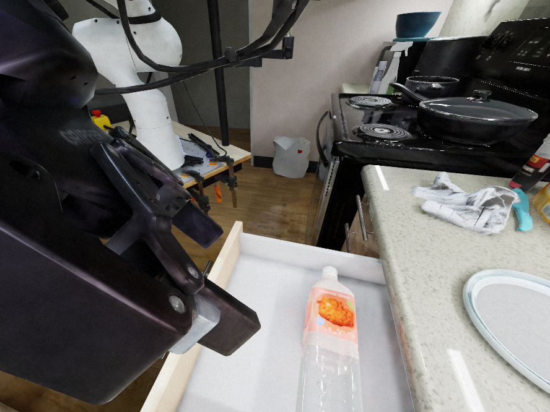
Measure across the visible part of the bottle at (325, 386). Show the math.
Real span ~ 8.8 cm
Endpoints: (298, 388), (361, 384)
Apparent span = sqrt((361 - 298)**2 + (388 - 384)**2) = 63 px
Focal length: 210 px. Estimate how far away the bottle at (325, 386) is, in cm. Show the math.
Distance from the camera = focal length * real span / apparent span = 210 * 8.8 / 63 = 29.3 cm
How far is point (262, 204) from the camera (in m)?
1.947
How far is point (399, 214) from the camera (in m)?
0.474
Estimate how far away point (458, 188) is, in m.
0.490
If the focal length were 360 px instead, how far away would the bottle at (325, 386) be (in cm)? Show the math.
Distance from the camera = focal length * real span / apparent span = 360 * 8.8 / 63 = 50.3 cm
